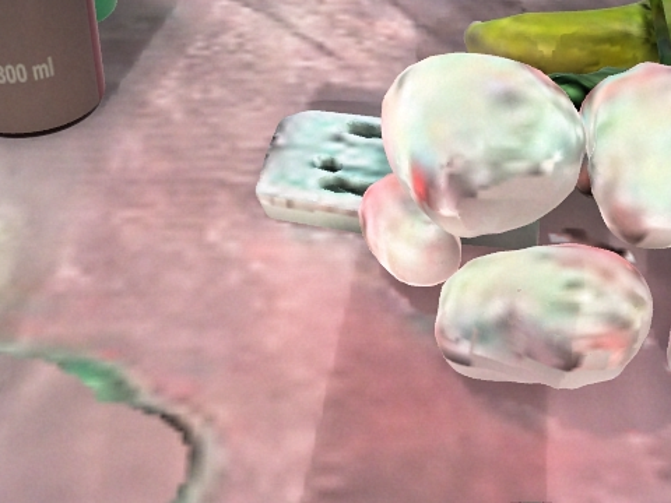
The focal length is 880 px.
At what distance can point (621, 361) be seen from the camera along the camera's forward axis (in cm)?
24.8

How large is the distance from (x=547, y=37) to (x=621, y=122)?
0.165m

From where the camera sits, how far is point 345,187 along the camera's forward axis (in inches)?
13.38

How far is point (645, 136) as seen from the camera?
0.792 feet

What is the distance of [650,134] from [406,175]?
70mm

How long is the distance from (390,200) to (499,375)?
0.213 ft

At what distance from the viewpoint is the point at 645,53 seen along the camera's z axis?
406 mm

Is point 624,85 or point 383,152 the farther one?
point 383,152

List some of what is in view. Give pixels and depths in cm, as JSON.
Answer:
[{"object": "flower bouquet", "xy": [604, 123], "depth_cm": 25.0}]

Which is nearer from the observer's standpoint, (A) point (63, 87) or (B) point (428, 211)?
(B) point (428, 211)

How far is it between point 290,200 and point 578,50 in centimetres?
16.2

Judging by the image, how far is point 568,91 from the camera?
0.333 meters

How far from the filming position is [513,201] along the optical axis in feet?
0.833

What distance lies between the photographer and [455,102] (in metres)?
0.246

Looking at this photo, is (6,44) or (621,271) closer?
(621,271)

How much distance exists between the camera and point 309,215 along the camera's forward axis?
0.331 metres

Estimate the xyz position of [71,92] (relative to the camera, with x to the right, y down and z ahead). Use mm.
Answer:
(-109, -66, 367)

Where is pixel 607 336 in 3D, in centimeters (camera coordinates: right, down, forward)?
(7.5, 2.3, 24.3)
